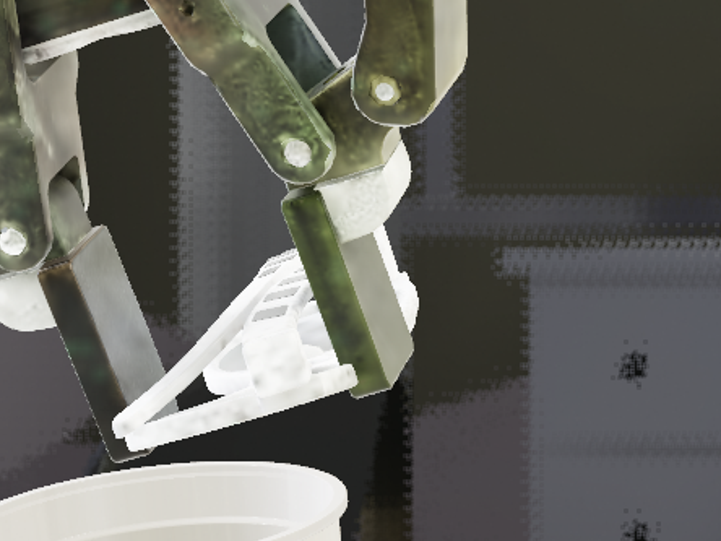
<question>How far apart, point to point, are point column 172, row 108 and point column 299, row 15 in centimetres?</question>
<answer>105</answer>
<question>How far apart, point to point, are the white sunglasses near column 255, row 369 and point column 552, row 275 in centimetres?</question>
<answer>99</answer>
<question>How far apart, point to point, are point column 359, row 512 and point column 367, row 382 in centimetres?</question>
<answer>103</answer>
